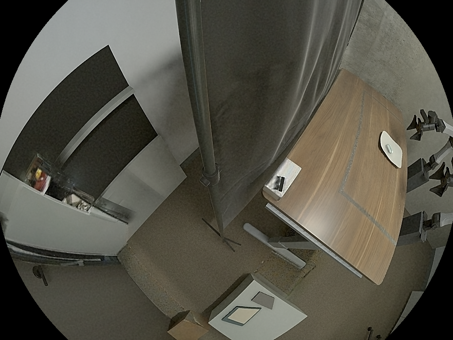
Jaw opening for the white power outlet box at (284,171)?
7.0 centimeters
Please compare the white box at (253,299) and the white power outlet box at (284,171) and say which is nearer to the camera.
the white power outlet box
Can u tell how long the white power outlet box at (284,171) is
14.6 centimeters
